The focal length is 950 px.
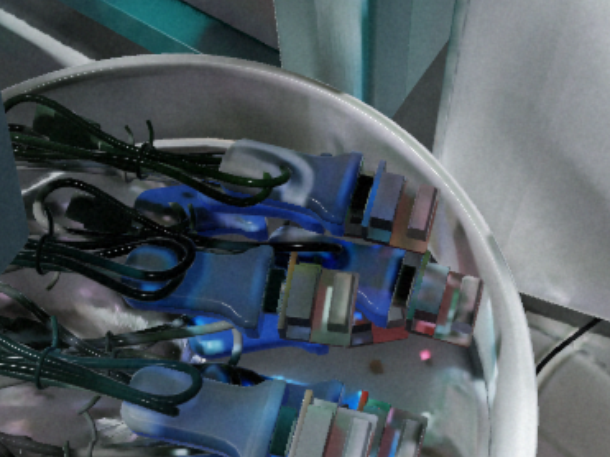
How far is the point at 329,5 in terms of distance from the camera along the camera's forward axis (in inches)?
18.43

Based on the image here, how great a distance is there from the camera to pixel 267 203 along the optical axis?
385mm

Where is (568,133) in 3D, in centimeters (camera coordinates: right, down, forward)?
(13.5, -4.8, 47.7)

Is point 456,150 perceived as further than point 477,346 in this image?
Yes

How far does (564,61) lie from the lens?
1.411 ft

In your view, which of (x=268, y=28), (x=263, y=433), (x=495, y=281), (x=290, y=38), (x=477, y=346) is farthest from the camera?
(x=268, y=28)

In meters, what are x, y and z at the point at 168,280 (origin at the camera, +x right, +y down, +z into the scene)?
(-0.050, 0.019, 0.358)

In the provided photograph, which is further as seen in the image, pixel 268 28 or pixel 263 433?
pixel 268 28

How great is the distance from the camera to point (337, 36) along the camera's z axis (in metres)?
0.491

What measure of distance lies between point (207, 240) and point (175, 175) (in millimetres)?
29

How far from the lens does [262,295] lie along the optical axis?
0.359 m

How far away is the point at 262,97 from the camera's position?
0.432 metres

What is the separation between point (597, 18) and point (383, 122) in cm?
10.3

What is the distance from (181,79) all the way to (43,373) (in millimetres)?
146

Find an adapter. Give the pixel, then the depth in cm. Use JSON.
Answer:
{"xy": [337, 180], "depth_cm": 37.9}

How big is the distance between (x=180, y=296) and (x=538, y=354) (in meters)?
0.410

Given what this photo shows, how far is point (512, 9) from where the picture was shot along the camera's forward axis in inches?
16.76

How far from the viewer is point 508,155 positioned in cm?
51.9
